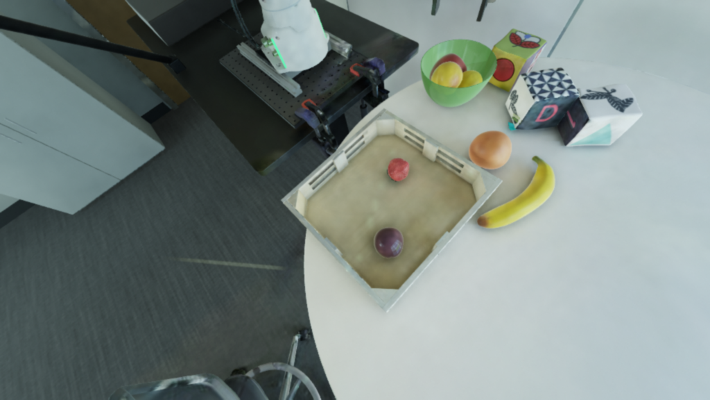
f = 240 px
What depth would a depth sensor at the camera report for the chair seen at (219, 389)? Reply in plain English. The image puts the chair seen at (219, 389) at a depth of 68.0 cm.
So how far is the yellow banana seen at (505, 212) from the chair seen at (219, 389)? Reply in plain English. The straight-line distance between the yellow banana seen at (505, 212) and the chair seen at (219, 389) is 87.4 cm.
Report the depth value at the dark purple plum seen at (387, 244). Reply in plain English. The camera sees the dark purple plum seen at (387, 244) at a depth of 40.1 cm.
